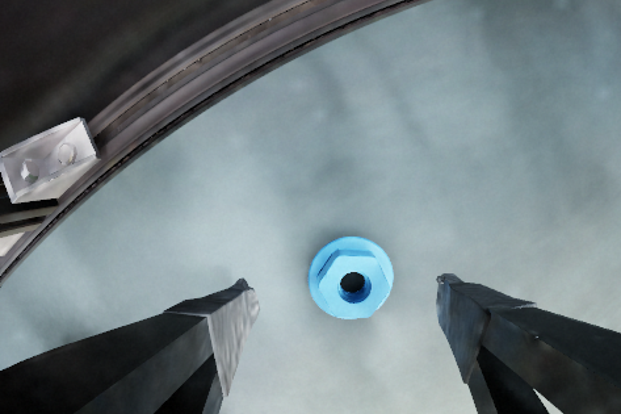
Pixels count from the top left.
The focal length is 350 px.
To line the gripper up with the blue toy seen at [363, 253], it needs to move 7 mm right.
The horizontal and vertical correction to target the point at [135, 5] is 61 mm left and 84 mm up.
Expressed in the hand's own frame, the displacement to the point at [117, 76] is 89 mm left, 64 mm up and 46 mm forward.
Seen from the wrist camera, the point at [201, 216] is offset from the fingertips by 57 mm left.
